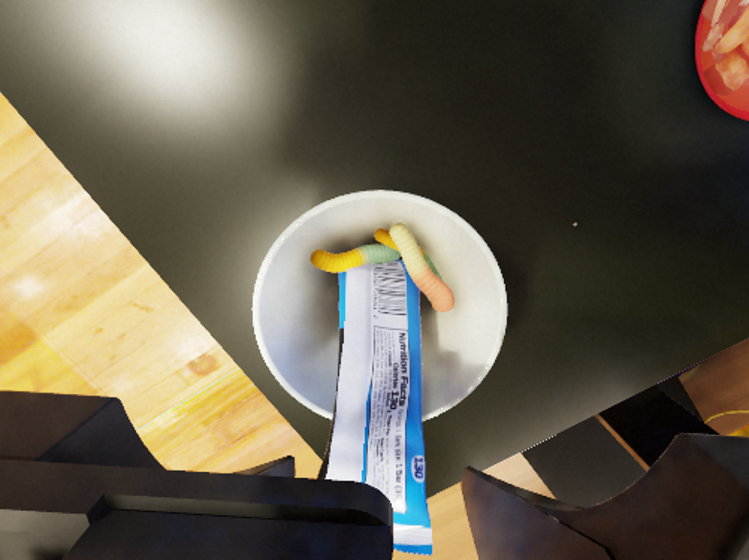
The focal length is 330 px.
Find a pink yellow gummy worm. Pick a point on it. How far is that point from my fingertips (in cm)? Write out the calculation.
Where the fingertips would meet: pixel (379, 469), depth ≈ 14.1 cm
Pink yellow gummy worm: pixel (434, 284), depth ≈ 17.5 cm
Ahead = object depth - fingertip depth = 17.5 - 14.1 = 3.4 cm
Right of the fingertips ≈ 2.9 cm
Down from the fingertips ≈ -7.9 cm
Total distance = √(ahead² + right² + down²) = √(3.4² + 2.9² + (-7.9)²) = 9.1 cm
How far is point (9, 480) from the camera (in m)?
0.033
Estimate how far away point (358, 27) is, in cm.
17.4
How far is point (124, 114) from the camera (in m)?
0.184
